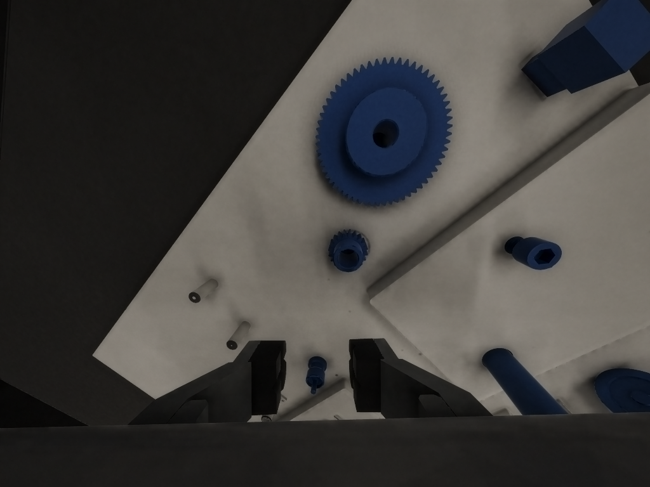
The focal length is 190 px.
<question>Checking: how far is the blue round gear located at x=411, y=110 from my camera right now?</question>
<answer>0.077 metres</answer>
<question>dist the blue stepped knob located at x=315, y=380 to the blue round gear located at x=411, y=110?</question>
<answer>0.167 metres</answer>
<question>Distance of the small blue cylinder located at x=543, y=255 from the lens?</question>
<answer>0.084 metres</answer>
